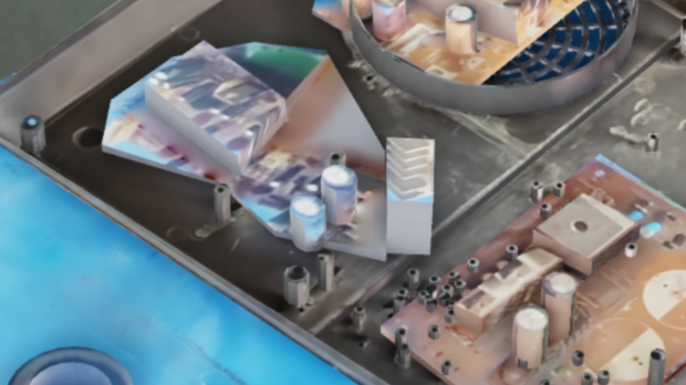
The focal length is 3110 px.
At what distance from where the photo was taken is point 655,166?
1310 mm

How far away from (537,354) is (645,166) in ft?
0.419

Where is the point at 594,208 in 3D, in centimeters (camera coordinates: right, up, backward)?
(10.3, -0.7, -127.4)

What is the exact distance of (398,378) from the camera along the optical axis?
4.018 ft

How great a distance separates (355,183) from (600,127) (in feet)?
0.412

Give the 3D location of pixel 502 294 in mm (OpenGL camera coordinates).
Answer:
(64, -41, -1240)

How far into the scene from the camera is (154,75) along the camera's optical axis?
51.80 inches

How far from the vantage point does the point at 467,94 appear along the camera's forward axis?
1.320 meters

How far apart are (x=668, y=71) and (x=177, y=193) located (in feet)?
0.738

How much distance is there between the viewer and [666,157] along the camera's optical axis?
1314 mm

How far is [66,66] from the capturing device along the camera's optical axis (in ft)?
4.352

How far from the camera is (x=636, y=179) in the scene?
1300 millimetres

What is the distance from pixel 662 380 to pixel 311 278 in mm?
150

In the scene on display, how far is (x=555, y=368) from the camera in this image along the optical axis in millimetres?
1224

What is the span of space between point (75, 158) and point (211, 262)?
84 mm

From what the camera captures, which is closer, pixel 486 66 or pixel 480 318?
pixel 480 318

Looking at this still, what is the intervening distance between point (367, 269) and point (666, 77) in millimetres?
177

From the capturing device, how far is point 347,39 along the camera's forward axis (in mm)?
1359

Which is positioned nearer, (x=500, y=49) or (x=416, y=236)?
(x=416, y=236)

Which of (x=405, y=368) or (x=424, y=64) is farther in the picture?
(x=424, y=64)

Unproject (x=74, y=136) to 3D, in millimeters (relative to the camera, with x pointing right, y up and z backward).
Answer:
(-113, 24, -1315)
